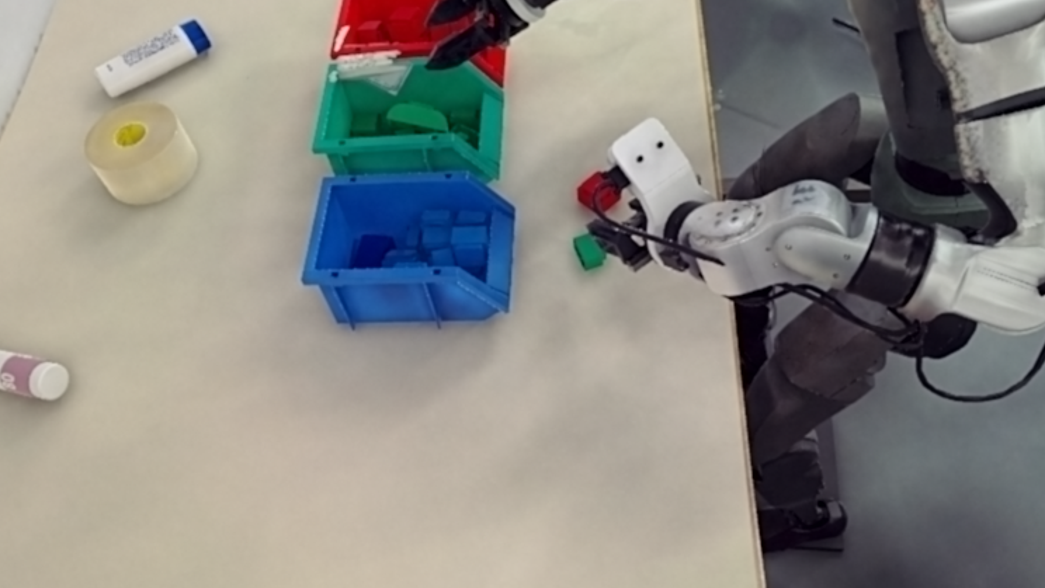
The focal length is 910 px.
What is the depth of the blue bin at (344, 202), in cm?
81.3
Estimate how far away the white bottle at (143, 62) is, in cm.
103.2
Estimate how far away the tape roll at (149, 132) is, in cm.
99.0
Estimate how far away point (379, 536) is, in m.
0.73
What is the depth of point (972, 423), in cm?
154.4
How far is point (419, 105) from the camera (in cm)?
92.0
